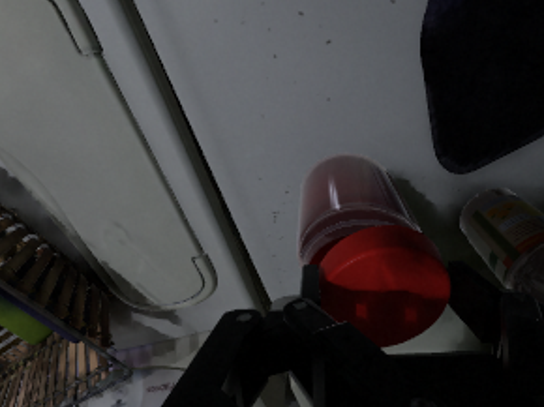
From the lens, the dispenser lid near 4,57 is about 31.1 cm away.
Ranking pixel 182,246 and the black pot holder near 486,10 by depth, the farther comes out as pixel 182,246.
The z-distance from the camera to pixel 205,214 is 36.6 cm.
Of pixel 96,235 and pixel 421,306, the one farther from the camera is pixel 96,235.
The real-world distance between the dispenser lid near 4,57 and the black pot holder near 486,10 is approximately 37.8 cm.
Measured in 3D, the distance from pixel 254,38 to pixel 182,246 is 21.2 cm.
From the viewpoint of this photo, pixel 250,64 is 30.9 cm away.
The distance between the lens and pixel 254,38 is 30.1 cm.
